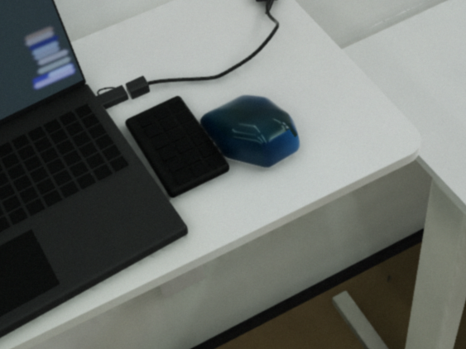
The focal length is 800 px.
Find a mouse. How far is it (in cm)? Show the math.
Location: (257, 144)
Endpoints: (220, 151), (286, 112)
Span in pixels = sqrt((286 - 220)^2 + (151 - 112)^2) = 77 px
True span: about 7.8 cm
Depth = focal length * true span / span in pixels = 800 * 7.8 / 77 = 81.0 cm
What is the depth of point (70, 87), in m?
0.907
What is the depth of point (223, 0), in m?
1.004
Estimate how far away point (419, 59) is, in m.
1.176
